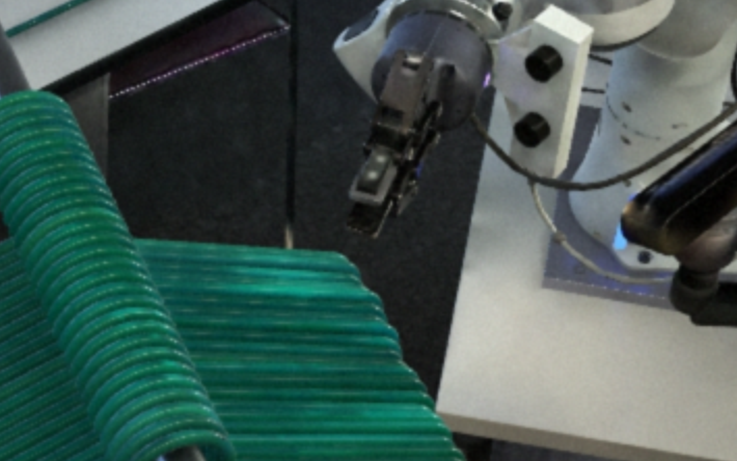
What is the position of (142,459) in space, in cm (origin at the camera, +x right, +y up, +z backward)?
(-10.7, -10.9, -126.0)

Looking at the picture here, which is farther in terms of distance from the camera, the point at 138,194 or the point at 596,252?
the point at 138,194

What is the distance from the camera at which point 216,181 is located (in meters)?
3.684

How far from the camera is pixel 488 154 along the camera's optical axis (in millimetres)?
2674

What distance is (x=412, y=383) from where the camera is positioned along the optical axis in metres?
1.551

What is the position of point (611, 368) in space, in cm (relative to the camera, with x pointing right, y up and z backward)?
(22.7, -12.9, -248.5)

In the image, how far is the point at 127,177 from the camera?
12.056 ft

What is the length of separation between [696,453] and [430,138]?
28.97 inches

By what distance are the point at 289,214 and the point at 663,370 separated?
1114 mm

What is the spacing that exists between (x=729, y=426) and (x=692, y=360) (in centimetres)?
8.4

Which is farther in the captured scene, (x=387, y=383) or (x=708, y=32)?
(x=708, y=32)

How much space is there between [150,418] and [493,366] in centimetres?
122.4

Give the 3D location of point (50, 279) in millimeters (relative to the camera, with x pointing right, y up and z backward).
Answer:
(-160, -25, -1343)

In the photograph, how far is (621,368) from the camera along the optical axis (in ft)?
8.155

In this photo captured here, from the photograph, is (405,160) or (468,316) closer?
(405,160)

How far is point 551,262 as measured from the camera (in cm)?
255.2

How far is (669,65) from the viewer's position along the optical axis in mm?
2429

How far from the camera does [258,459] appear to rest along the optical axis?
1436 millimetres

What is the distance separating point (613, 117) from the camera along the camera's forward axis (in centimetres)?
250.0

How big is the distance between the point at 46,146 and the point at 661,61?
3.700 feet

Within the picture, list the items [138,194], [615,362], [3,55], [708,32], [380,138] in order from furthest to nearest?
[138,194] > [615,362] > [708,32] > [380,138] > [3,55]

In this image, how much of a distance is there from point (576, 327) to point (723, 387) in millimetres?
150

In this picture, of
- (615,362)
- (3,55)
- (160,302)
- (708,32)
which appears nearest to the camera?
(160,302)
